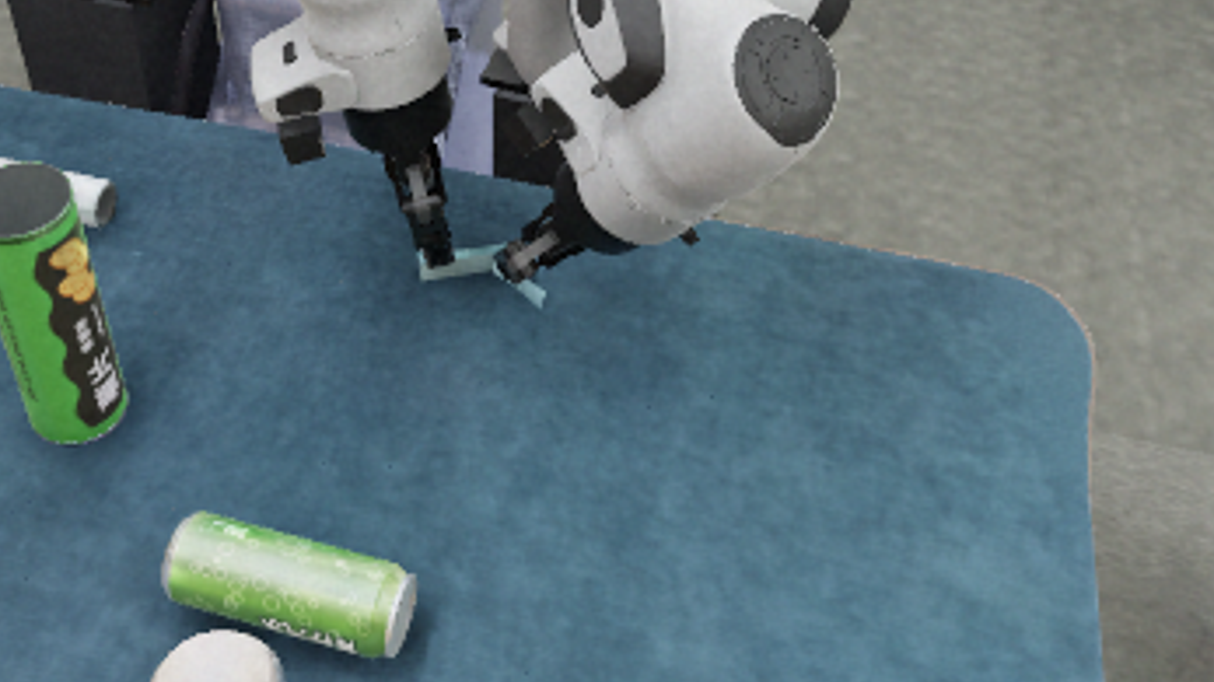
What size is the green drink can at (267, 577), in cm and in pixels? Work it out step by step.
Real span ≈ 15.3 cm
Opposite edges: (166, 549), (410, 618)
Span in the image = √((410 − 166)² + (618 − 549)²) = 254 px
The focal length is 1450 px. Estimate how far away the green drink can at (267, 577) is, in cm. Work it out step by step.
Distance from the camera = focal length × real span / span in the image = 1450 × 15.3 / 254 = 87.3 cm
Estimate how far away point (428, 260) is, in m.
1.064
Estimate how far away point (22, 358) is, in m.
0.930
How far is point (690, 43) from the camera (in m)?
0.790
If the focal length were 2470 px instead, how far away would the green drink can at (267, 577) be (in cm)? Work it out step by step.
Distance from the camera = focal length × real span / span in the image = 2470 × 15.3 / 254 = 148.8 cm
